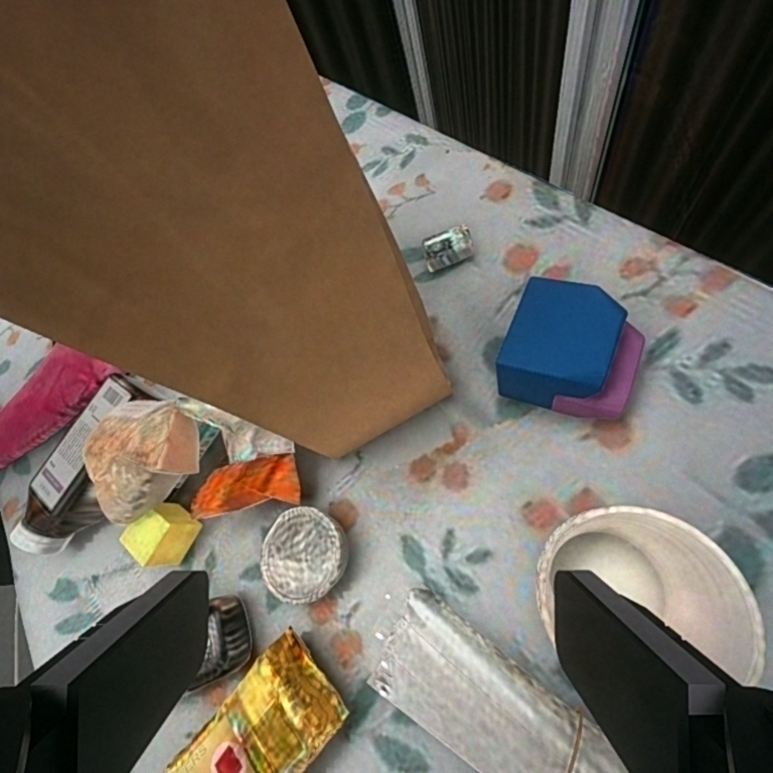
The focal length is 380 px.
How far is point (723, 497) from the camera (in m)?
0.21
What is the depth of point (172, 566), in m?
0.30
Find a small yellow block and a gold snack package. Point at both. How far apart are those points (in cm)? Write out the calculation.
Small yellow block: pixel (169, 523), depth ≈ 27.8 cm
Gold snack package: pixel (289, 733), depth ≈ 20.1 cm
Offset in the image plane ≈ 13.6 cm
Depth offset = 27.8 − 20.1 = 7.7 cm
Distance = √(offset in the image plane² + depth offset²) = √(13.6² + 7.7²) = 15.6 cm
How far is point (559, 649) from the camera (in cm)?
8.6
